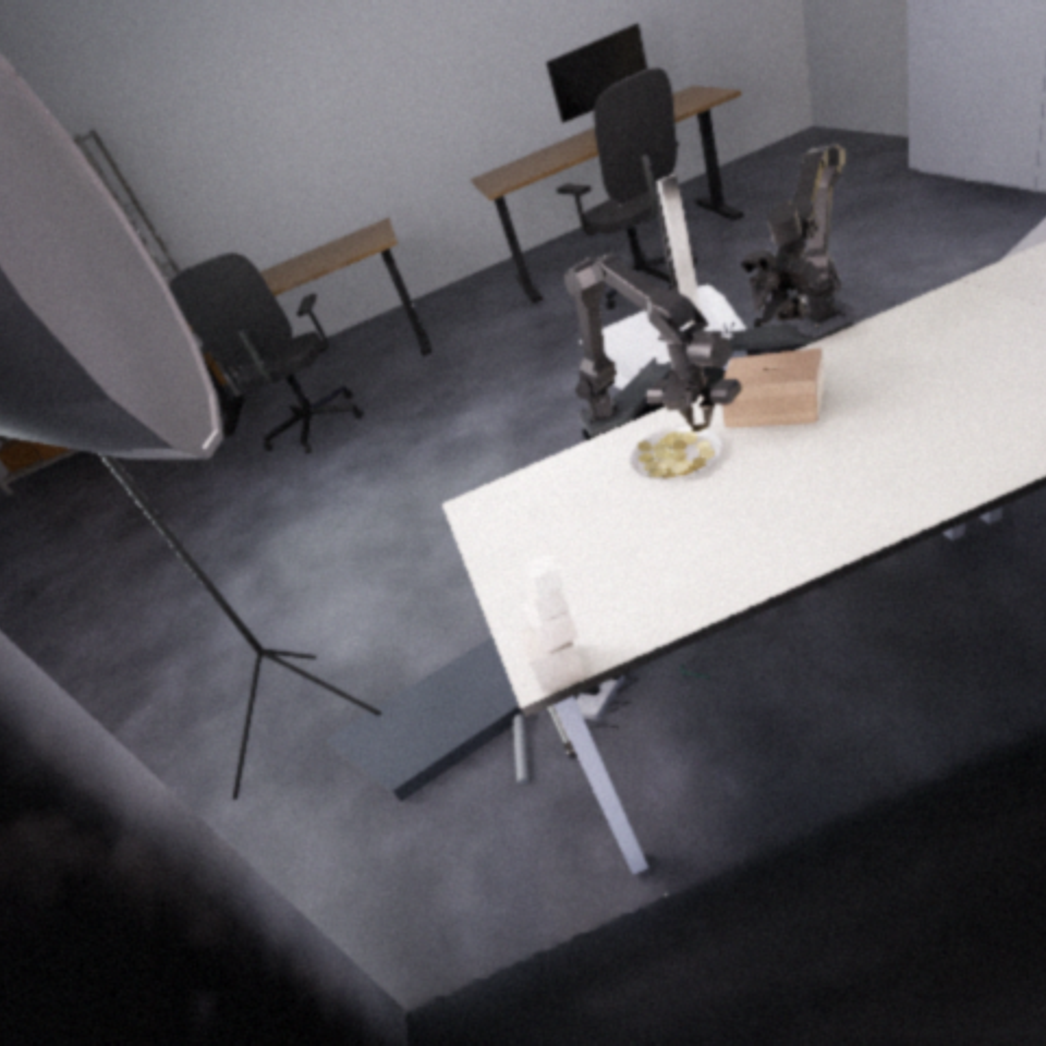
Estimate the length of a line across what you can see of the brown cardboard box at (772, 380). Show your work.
Physical size: about 16.2 cm
Edges: (771, 353), (775, 424)
Size in pixels = sqrt((775 - 771)^2 + (424 - 353)^2) = 71 px
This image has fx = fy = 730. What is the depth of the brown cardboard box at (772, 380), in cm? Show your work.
Depth = focal length * physical size / size in pixels = 730 * 16.2 / 71 = 166.6 cm
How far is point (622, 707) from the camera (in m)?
2.066
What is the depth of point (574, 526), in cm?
154.1
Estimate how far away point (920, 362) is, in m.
1.580
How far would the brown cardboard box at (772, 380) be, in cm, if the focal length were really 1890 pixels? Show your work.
Depth = focal length * physical size / size in pixels = 1890 * 16.2 / 71 = 431.2 cm
